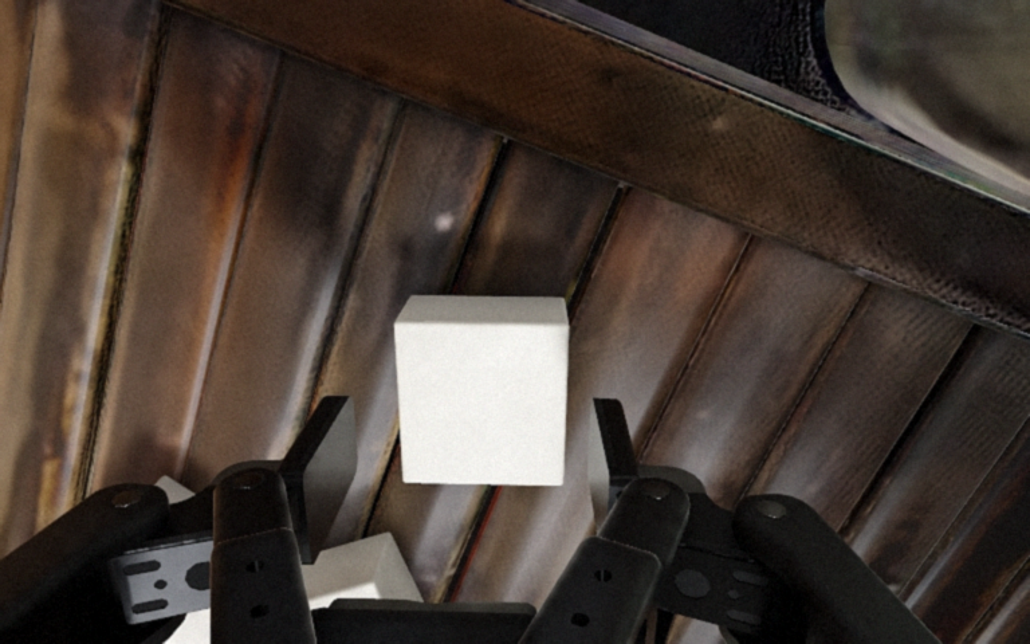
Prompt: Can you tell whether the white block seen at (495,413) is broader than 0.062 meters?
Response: No.

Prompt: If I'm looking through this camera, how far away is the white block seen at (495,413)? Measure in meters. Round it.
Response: 0.18 meters.

